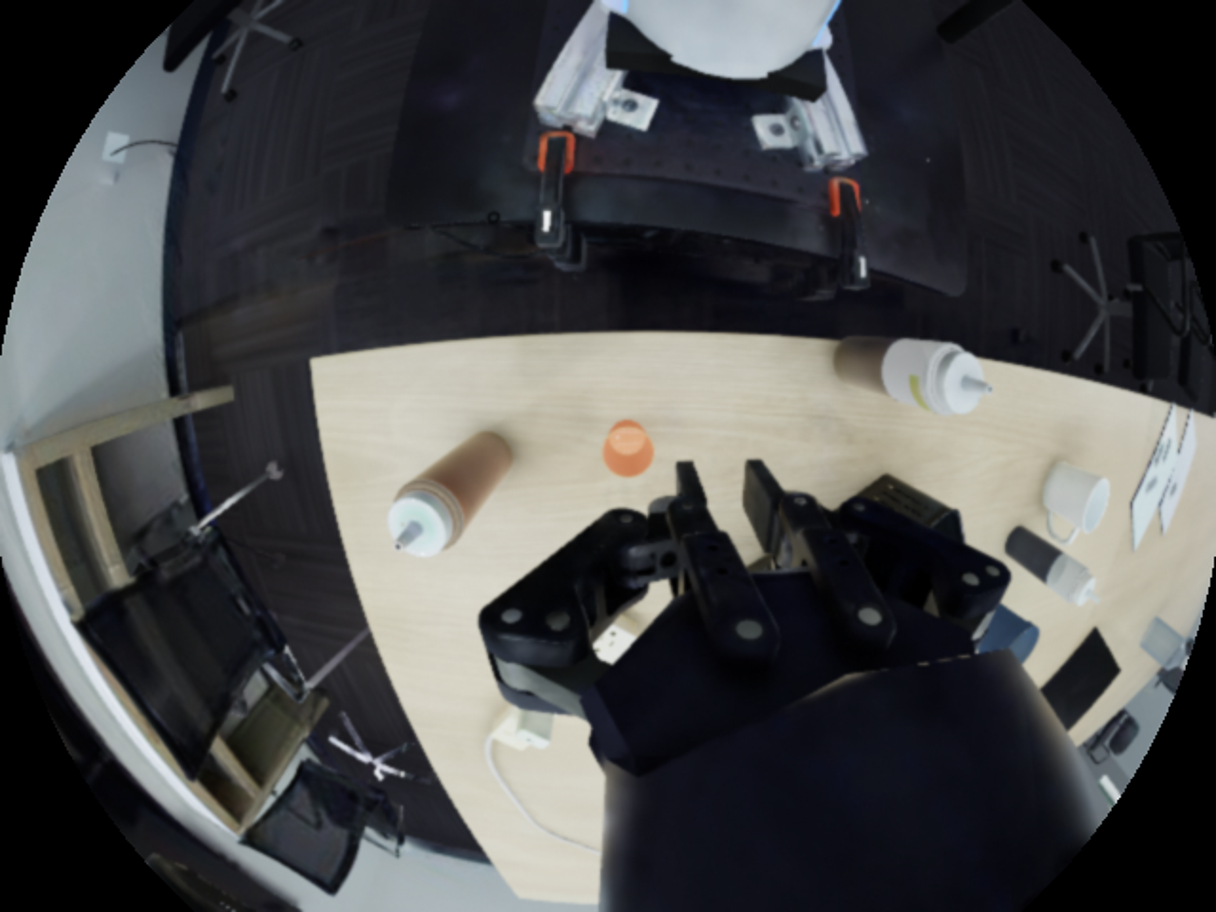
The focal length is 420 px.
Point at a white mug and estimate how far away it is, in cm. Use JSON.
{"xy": [1074, 485], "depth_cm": 31.0}
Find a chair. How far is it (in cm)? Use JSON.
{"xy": [209, 629], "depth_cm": 67.7}
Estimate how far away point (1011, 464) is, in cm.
36.3
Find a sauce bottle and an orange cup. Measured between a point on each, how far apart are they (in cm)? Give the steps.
Sauce bottle: at (474, 472), depth ≈ 28.6 cm
Orange cup: at (622, 460), depth ≈ 36.0 cm
Difference in the image plane ≈ 10.6 cm
Depth difference = 36.0 - 28.6 = 7.4 cm
Distance = √(difference in the image plane² + depth difference²) = √(10.6² + 7.4²) = 12.9 cm
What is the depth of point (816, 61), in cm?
19.8
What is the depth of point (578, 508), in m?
0.390
